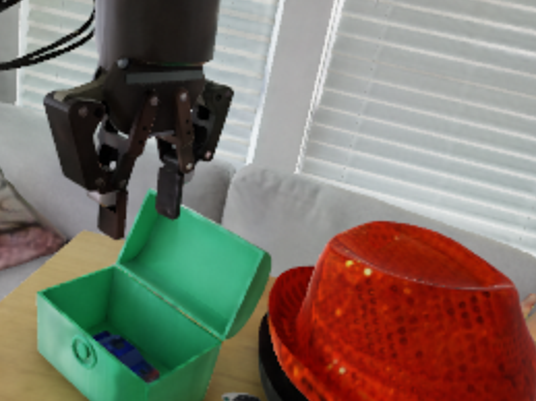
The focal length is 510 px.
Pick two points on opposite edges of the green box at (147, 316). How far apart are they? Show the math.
Physical size ≈ 16.6 cm
Edge pixels: (78, 389), (229, 231)
Size in pixels = √((229 - 78)² + (389 - 231)²) = 219 px
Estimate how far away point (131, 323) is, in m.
0.456
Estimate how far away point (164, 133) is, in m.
0.348
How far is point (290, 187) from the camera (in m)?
1.469
